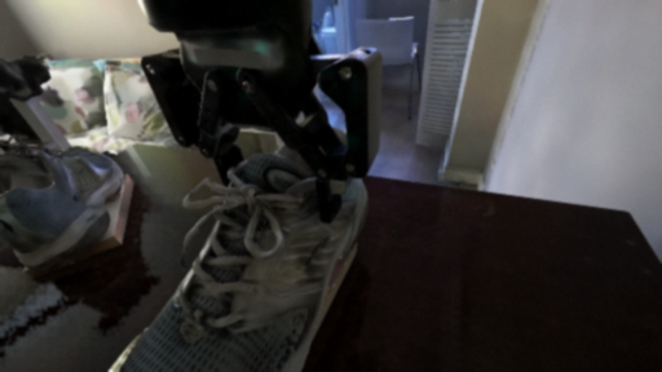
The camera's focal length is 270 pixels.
<question>Along the viewing direction, how far away is the grey shoe at (53, 202)?
Options: 320 millimeters | 179 millimeters</question>
<answer>320 millimeters</answer>
<question>Of the two, the spot at (219, 82) and the spot at (45, 282), which one is farther back?
Options: the spot at (45, 282) | the spot at (219, 82)</question>
<answer>the spot at (45, 282)</answer>
<question>Between the spot at (264, 98) and the spot at (557, 26), which is nearer the lens?
Options: the spot at (264, 98) | the spot at (557, 26)</question>
<answer>the spot at (264, 98)</answer>
<question>Kindly provide the distance between the spot at (264, 98) and the grey shoe at (53, 202).
Options: 732 millimeters | 86 millimeters | 359 millimeters | 176 millimeters</question>
<answer>359 millimeters</answer>
<question>Can you tell how far the spot at (10, 328) is from the camera?
Options: 645 millimeters | 436 millimeters | 294 millimeters | 198 millimeters</question>
<answer>294 millimeters</answer>
<question>Please tell me the depth of the spot at (241, 23) as seen from the camera.
Options: 104 millimeters | 56 millimeters</question>
<answer>104 millimeters</answer>
<question>how far is it the spot at (557, 26) to the spot at (241, 23)
Options: 1072 millimeters | 2079 millimeters</question>
<answer>1072 millimeters</answer>
